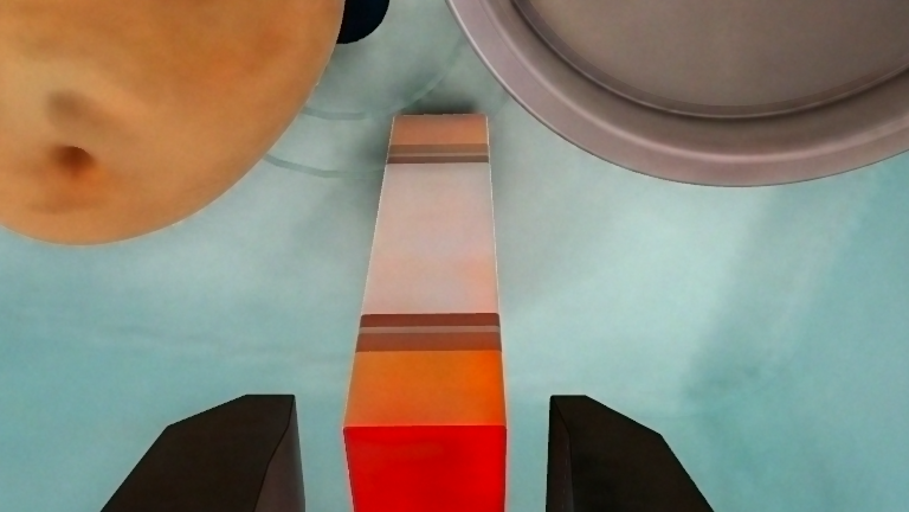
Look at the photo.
Where does the surface at [212, 140] sit laterally compared with the fingertips?
1: right by 1 in 2: left by 1 in
2
distance gripper fingertips→the surface at [890, 485]?
1: 5 in 2: 3 in
2
sideways move needed to align with the surface at [279, 142]?
1: left by 1 in 2: right by 1 in
1
Determine the axial distance between the fingertips and the surface at [279, 142].
1: 2 in 2: 1 in
1
